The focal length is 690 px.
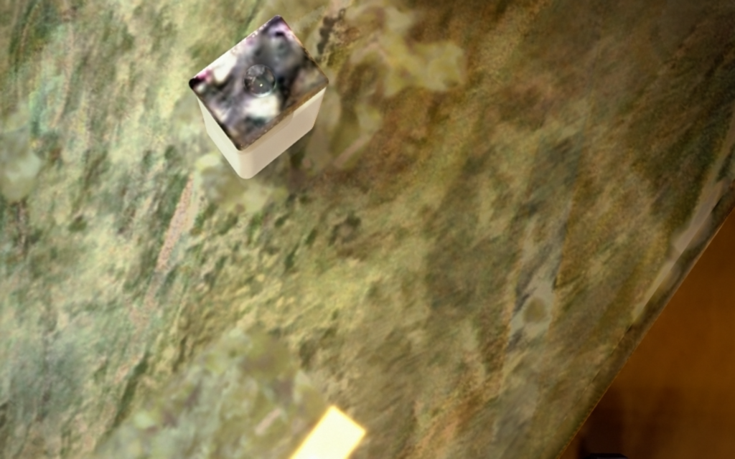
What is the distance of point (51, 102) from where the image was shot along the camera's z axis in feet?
1.30

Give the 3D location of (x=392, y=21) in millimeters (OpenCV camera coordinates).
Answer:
(16, -131, 431)

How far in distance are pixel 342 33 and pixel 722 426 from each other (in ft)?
4.56

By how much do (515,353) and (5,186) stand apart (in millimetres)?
320

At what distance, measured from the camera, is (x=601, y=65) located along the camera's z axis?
45.2 cm

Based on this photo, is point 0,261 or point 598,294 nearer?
point 0,261

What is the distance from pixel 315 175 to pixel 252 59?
10.9 centimetres

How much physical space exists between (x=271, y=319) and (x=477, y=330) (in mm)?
128

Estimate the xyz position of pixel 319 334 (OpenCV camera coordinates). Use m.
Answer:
(-0.029, 0.064, 0.415)

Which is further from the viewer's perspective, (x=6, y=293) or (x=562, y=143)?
(x=562, y=143)

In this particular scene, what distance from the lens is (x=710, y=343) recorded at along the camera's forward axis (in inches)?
57.33

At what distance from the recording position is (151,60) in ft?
1.33

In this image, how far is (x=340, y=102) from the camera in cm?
42.4

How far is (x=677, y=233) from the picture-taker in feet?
1.49

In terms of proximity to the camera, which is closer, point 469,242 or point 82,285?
point 82,285

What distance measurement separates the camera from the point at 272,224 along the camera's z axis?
414mm

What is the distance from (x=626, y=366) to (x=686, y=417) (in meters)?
0.17

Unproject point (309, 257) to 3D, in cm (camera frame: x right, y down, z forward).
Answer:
(-3.5, 1.7, 41.6)

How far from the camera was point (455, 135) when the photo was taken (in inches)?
17.09

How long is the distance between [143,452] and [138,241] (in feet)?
0.40

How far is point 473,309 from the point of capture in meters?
0.43
